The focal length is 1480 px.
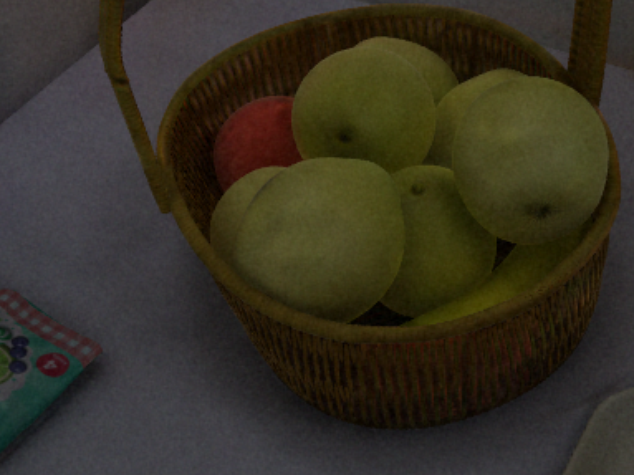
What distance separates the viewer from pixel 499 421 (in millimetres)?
711

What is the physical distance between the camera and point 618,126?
86.0cm

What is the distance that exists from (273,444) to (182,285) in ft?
0.428

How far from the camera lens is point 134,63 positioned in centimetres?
97.9

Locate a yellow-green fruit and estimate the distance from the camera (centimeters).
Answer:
(527, 179), 66.4 centimeters

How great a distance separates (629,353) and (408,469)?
12.8cm

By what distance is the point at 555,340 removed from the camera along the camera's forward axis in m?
0.700

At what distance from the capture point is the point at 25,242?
2.823 feet

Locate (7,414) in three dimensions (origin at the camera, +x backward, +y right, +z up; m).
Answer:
(-0.738, -0.154, -0.088)

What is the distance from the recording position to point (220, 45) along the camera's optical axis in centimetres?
98.0

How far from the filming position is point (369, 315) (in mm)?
766

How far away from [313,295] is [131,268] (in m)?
0.202

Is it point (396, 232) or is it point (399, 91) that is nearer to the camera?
point (396, 232)

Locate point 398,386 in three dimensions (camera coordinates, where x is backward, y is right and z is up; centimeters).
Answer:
(-68.0, 3.7, -6.9)

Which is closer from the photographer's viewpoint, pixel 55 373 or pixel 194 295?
pixel 55 373

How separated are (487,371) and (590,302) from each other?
0.071 metres

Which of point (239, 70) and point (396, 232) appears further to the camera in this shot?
point (239, 70)

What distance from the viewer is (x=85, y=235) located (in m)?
0.857
